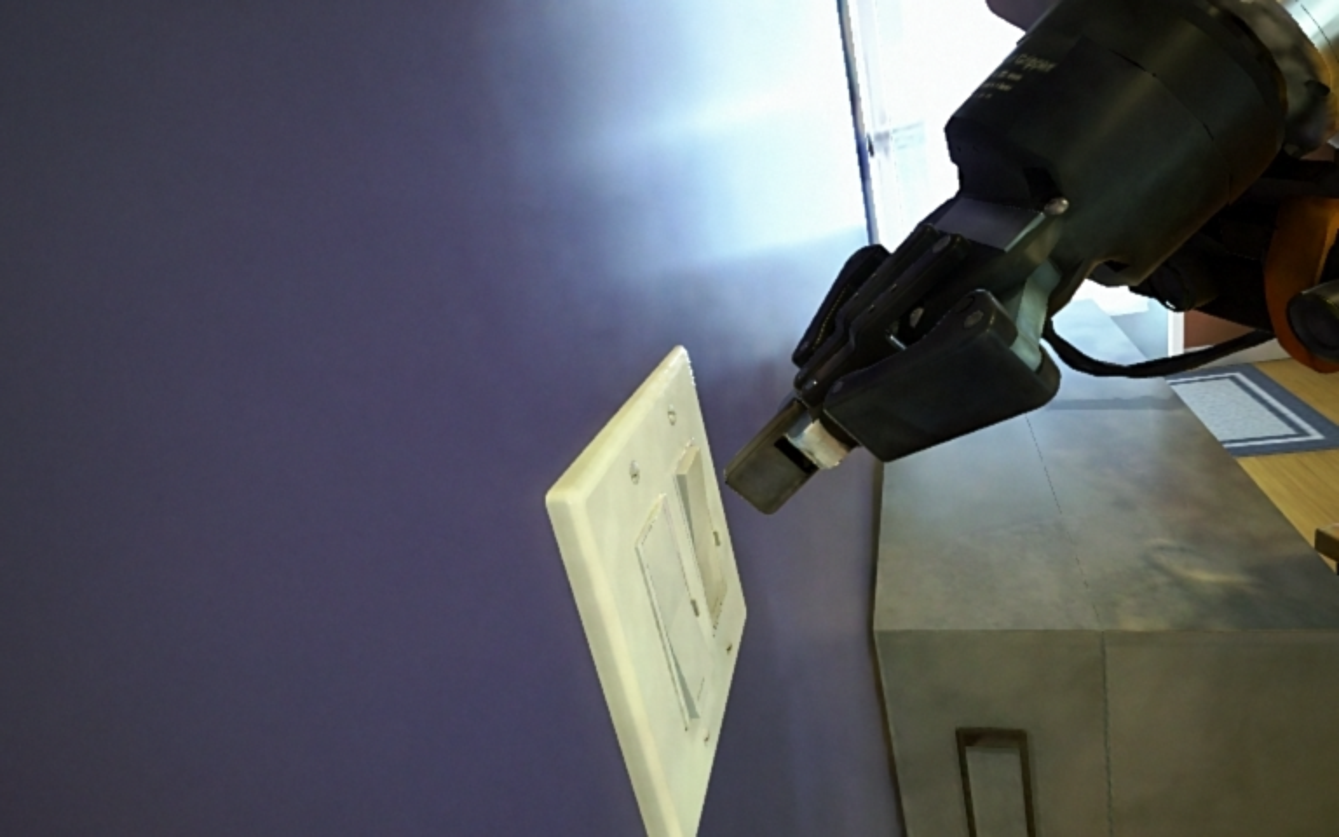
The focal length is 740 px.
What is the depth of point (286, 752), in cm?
10.0
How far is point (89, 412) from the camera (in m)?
0.081
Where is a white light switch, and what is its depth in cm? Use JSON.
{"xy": [616, 583], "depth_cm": 18.9}
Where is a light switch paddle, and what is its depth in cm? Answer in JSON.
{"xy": [666, 576], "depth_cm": 22.3}
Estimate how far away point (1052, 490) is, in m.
0.991
